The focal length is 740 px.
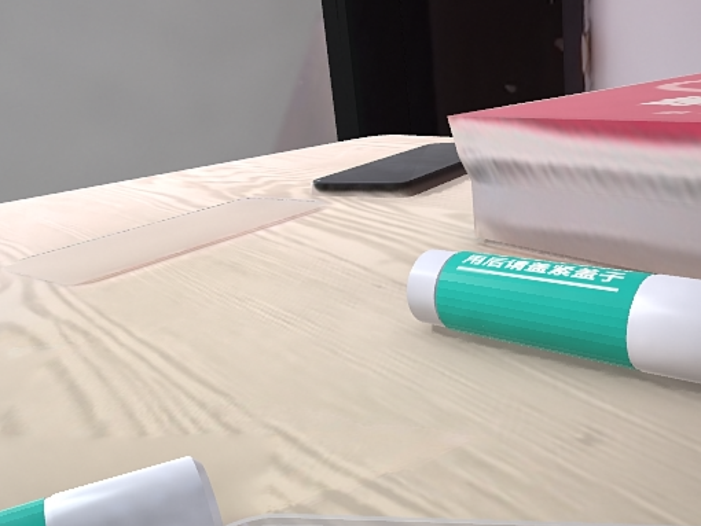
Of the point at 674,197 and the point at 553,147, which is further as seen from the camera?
the point at 553,147

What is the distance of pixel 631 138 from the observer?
0.24m

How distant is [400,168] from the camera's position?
0.51 m

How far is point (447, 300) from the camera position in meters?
0.22

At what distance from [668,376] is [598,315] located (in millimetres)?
23

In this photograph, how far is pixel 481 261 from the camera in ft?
0.71

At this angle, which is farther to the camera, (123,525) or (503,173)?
(503,173)

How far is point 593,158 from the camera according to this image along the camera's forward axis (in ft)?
0.85

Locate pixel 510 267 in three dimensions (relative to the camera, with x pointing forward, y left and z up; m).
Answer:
(0.209, -0.045, -0.001)

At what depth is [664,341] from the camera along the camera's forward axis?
0.17 metres

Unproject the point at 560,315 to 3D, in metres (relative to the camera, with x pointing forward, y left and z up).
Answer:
(0.193, -0.055, -0.014)

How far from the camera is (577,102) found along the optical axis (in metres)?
0.32

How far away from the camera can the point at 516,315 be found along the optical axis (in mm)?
202

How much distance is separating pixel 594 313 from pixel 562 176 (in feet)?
0.34

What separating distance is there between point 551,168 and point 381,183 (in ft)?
0.64

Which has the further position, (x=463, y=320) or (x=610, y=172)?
(x=610, y=172)

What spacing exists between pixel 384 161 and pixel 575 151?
0.966 ft
